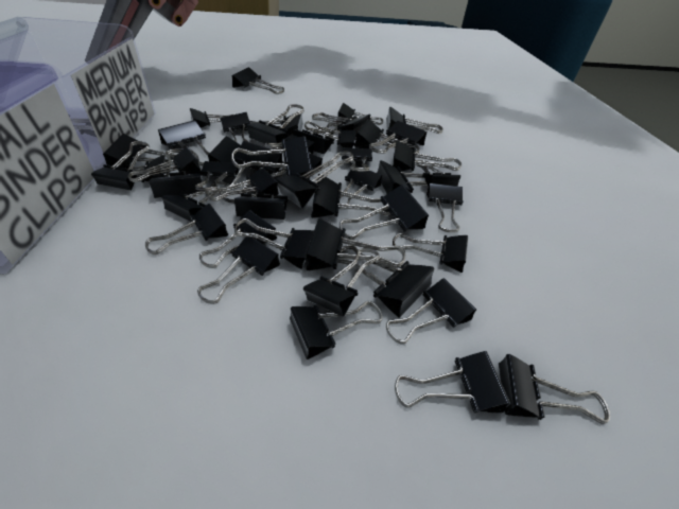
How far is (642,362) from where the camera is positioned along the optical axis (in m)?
0.14

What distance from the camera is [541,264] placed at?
17.5 cm

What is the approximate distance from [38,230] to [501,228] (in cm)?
22.6

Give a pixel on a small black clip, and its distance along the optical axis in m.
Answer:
(321,291), 0.141 m

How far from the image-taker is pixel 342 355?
0.433 ft

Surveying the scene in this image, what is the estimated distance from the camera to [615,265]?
17.8cm

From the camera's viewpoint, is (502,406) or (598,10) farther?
(598,10)

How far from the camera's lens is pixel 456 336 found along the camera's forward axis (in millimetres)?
141

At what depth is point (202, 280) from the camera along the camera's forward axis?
15.4 cm

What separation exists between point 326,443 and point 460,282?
0.299 feet

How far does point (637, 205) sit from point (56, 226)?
321 millimetres

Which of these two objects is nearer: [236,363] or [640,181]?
[236,363]

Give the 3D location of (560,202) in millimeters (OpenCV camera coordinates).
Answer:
(133, -32, 217)

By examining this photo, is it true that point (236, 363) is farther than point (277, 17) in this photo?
No

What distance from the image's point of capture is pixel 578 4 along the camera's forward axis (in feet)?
3.49

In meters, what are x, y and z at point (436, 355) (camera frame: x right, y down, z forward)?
(0.036, 0.038, 0.134)

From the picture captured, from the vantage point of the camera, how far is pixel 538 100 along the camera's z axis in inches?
13.55

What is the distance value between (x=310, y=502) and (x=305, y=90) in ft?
1.02

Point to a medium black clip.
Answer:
[354, 121]
